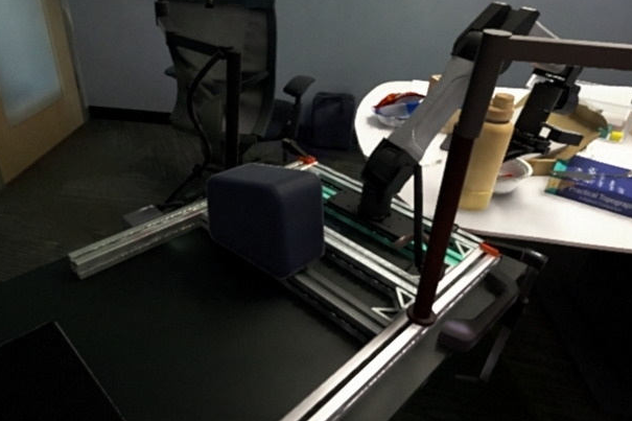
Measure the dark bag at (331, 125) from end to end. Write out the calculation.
True size ≈ 36.4 cm
Endpoints: (329, 148), (335, 93)
Apparent size = √((335 - 329)² + (148 - 93)²) = 55 px
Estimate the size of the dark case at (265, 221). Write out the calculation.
True size ≈ 19.3 cm
Endpoints: (263, 164), (267, 273)
Apparent size = √((267 - 263)² + (273 - 164)²) = 109 px
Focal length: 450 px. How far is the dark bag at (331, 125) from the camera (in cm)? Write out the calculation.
Distance = focal length × true size / apparent size = 450 × 36.4 / 55 = 297.8 cm
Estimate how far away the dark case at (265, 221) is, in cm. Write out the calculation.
Distance = focal length × true size / apparent size = 450 × 19.3 / 109 = 79.7 cm
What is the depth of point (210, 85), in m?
2.051
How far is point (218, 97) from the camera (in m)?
1.951
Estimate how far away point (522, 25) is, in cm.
78.1
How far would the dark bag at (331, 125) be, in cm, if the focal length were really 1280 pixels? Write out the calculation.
Distance = focal length × true size / apparent size = 1280 × 36.4 / 55 = 847.1 cm
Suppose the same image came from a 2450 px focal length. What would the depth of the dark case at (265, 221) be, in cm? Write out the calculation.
Distance = focal length × true size / apparent size = 2450 × 19.3 / 109 = 433.8 cm
